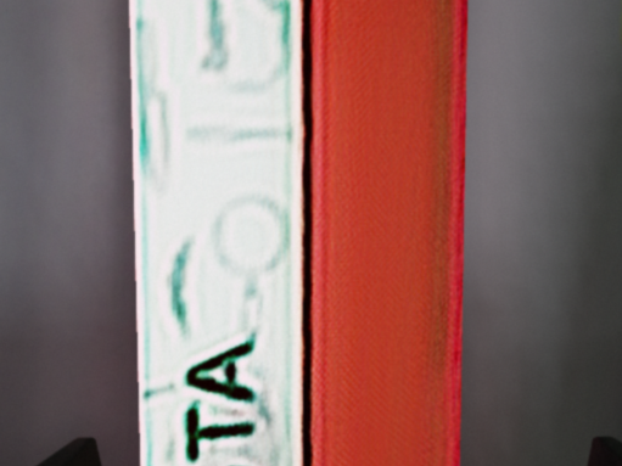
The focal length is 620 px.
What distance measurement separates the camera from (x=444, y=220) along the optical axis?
121 millimetres

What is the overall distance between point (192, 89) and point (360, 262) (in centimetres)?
4.4

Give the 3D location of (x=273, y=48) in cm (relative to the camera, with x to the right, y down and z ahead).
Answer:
(-0.7, -3.3, 11.1)

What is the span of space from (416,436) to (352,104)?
6.6 centimetres

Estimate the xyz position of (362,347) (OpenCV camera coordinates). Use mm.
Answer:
(10, 22, 119)

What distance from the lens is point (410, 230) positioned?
0.120m

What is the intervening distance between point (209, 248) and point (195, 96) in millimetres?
27

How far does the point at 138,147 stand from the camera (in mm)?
108

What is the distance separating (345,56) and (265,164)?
0.025 meters

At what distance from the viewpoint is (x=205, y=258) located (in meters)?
0.112

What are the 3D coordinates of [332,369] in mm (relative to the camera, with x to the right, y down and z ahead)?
(4, 26, 119)

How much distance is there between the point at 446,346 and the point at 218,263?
0.048 metres

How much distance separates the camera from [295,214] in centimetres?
11.5

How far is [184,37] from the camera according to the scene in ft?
0.354

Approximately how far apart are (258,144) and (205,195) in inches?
0.52

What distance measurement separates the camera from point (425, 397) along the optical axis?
12.3cm

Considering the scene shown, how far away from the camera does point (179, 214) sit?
0.110 m

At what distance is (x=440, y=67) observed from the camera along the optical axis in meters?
0.118
